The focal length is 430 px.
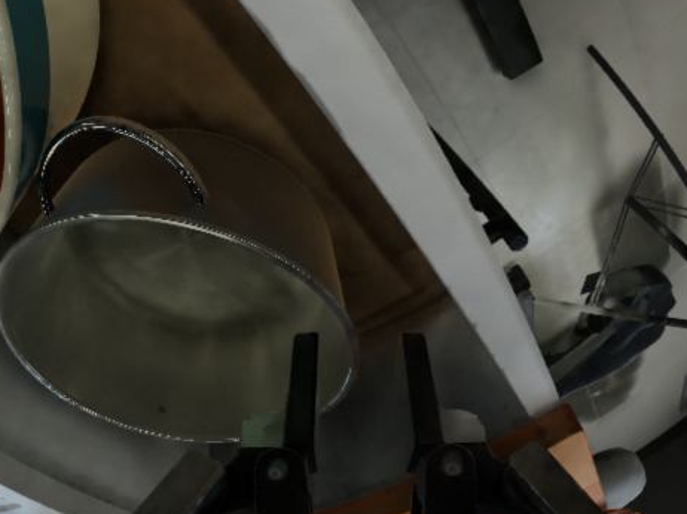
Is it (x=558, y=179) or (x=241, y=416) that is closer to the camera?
(x=241, y=416)

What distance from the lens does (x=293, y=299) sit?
194mm

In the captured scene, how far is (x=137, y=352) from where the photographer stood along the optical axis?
0.181m

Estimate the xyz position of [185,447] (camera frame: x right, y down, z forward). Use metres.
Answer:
(-0.078, 0.097, 0.193)

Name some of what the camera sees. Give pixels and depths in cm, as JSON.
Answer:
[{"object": "silver metal pot", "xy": [97, 300], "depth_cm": 17.4}]

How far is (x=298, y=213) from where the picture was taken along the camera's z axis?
12.6 centimetres

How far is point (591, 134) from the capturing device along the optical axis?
28.28 inches

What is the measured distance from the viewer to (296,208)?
12.7 cm

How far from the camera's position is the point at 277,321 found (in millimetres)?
199

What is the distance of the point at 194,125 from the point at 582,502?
155 mm

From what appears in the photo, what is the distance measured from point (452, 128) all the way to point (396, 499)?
2.070 feet

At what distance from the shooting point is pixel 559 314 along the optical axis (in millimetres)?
1046

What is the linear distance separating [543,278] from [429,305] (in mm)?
866

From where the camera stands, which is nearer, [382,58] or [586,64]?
[382,58]

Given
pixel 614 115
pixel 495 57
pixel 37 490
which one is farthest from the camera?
pixel 614 115

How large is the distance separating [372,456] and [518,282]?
0.773 meters

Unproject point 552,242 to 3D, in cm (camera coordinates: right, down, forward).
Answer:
(46.0, -2.5, 87.6)

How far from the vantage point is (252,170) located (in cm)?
12.3
